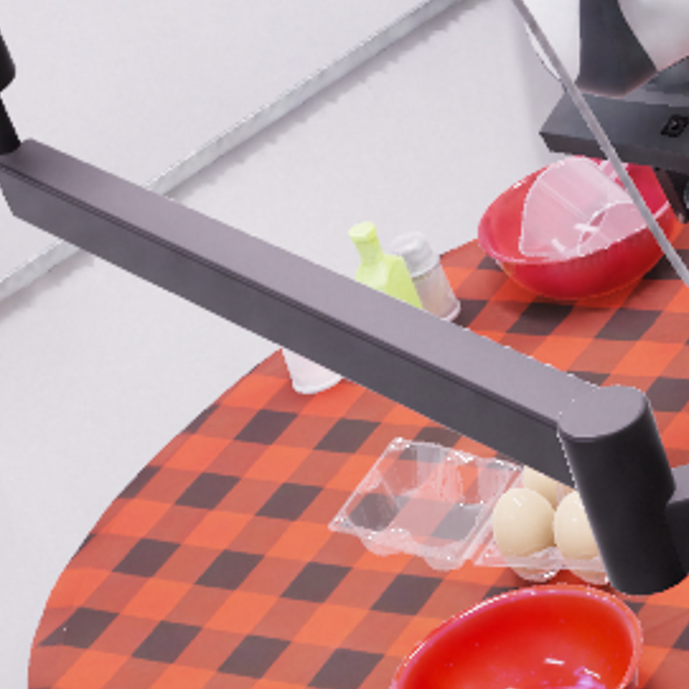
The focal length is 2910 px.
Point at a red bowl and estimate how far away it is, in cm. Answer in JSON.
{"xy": [555, 677], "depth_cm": 185.3}
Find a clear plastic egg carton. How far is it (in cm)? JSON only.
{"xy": [410, 509], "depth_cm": 203.2}
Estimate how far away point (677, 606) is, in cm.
188.6
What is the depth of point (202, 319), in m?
3.141
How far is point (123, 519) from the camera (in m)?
2.179
